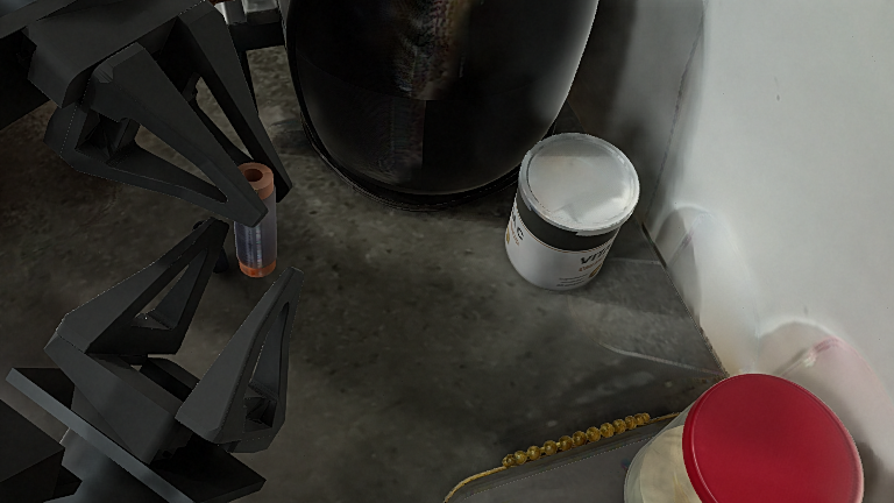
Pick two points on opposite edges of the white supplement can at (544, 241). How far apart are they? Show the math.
True span ≈ 8.7 cm
Edge pixels: (507, 227), (601, 264)
Apparent span = √((601 - 507)² + (264 - 227)²) = 101 px
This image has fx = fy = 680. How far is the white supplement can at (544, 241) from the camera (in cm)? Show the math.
Distance = focal length · true span / apparent span = 680 · 8.7 / 101 = 58.6 cm
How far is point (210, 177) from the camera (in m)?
0.266
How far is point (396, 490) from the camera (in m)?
0.512
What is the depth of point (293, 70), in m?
0.552
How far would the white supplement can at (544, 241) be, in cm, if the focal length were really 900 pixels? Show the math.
Distance = focal length · true span / apparent span = 900 · 8.7 / 101 = 77.5 cm
